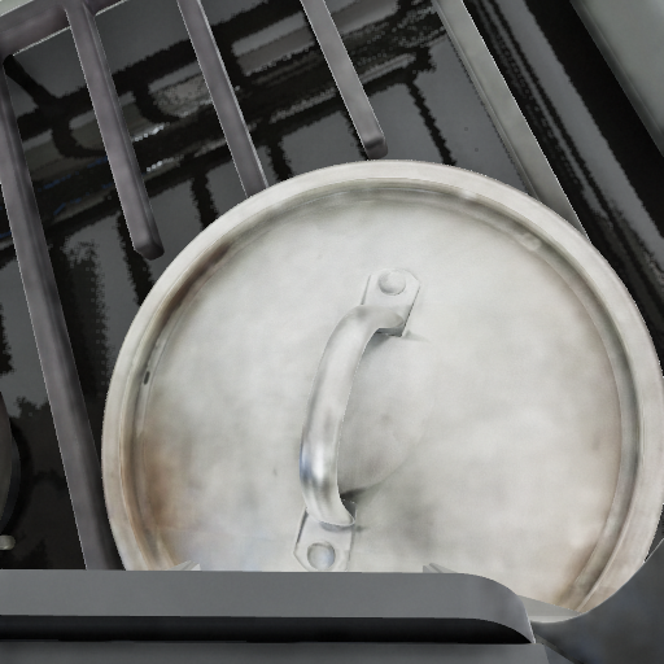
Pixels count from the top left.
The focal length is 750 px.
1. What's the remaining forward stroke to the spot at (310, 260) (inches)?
Approximately 5.5in.
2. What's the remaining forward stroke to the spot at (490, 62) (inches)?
Approximately 7.6in.
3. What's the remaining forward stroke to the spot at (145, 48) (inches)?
Approximately 11.6in.
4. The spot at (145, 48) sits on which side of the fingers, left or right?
Left.
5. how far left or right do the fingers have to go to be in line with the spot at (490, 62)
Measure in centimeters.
6.9cm right.
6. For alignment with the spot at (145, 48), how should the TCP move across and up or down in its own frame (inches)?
3.4in left; 2.0in up.
